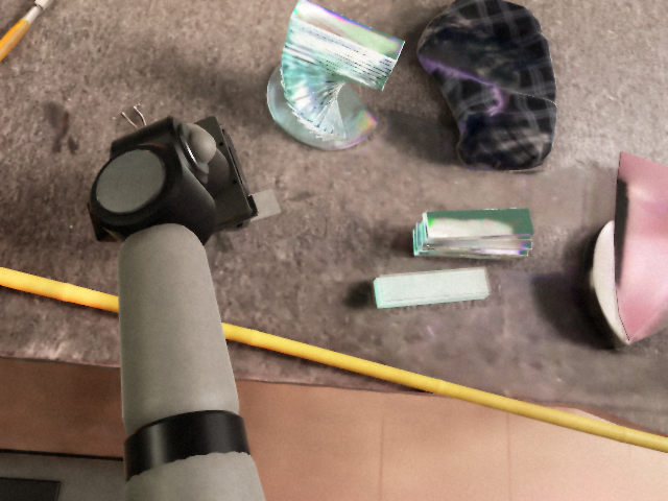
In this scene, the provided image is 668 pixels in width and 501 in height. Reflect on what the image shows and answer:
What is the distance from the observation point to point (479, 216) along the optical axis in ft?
2.118

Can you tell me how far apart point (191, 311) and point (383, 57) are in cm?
38.1

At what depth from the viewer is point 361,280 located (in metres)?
0.648

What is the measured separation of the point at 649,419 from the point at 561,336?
123 mm

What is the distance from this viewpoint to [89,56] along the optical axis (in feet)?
2.281

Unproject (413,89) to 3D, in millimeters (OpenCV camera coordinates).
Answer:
(99, -199, 740)

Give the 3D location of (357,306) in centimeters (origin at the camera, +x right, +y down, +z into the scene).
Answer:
(2.5, 5.9, 63.7)

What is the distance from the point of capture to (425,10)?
78.4 centimetres

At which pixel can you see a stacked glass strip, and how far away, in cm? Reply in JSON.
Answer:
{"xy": [455, 230], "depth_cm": 63.6}

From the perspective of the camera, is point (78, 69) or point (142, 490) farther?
point (78, 69)

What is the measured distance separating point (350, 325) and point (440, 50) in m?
0.355

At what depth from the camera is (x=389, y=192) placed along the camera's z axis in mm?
688

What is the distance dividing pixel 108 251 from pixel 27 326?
0.104m

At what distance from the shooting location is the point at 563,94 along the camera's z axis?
76.8 centimetres

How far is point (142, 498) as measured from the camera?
0.917 ft

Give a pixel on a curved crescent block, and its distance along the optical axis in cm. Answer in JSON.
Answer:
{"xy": [603, 256], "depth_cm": 67.2}

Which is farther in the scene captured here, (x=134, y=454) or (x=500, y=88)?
(x=500, y=88)

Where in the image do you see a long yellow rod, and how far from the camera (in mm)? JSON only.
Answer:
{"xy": [583, 422], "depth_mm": 613}

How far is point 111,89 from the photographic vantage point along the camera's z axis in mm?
685
